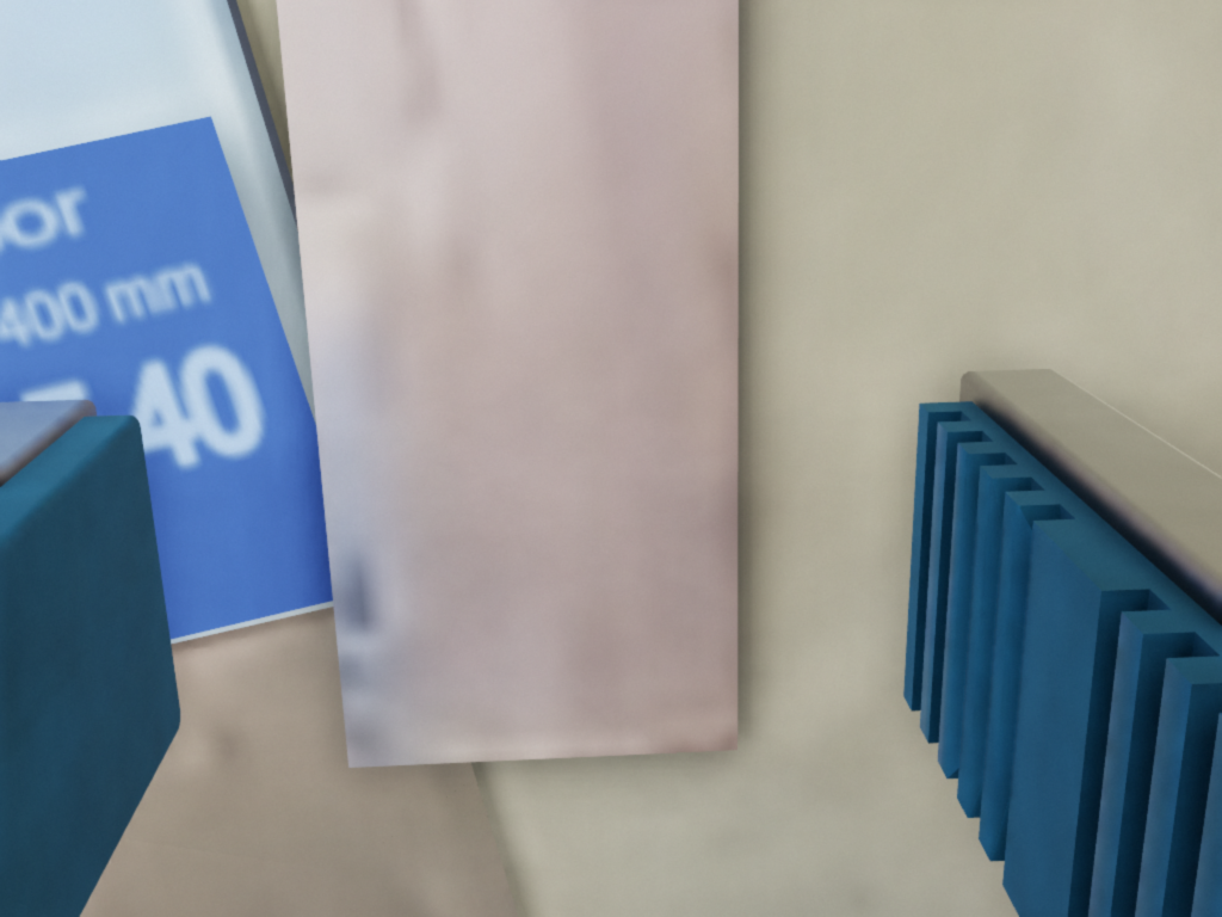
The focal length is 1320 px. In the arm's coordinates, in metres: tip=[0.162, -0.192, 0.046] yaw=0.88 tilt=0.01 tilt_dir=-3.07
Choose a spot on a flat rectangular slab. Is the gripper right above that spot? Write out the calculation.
Flat rectangular slab: pixel (466, 553)
Where the gripper would land: (542, 467)
Error right in the image ≈ -0.007 m
Error up in the image ≈ -0.007 m
Image right, in the arm's axes = (cos(yaw), sin(yaw)) = (cos(0.88), sin(0.88)) = (0.637, 0.771)
Image up, in the arm's axes = (-sin(yaw), cos(yaw)) = (-0.771, 0.637)
Move = error right · image right + error up · image up = -0.007 · (0.637, 0.771) + (-0.007) · (-0.771, 0.637) = (0.001, -0.010) m
Goal = tip + move = (0.162, -0.192) + (0.001, -0.010) = (0.163, -0.202) m
Distance to move = √(0.001² + (-0.010)²) = 0.010 m
Lined up (within 0.02 m)? 0.010 < 0.02, so yes
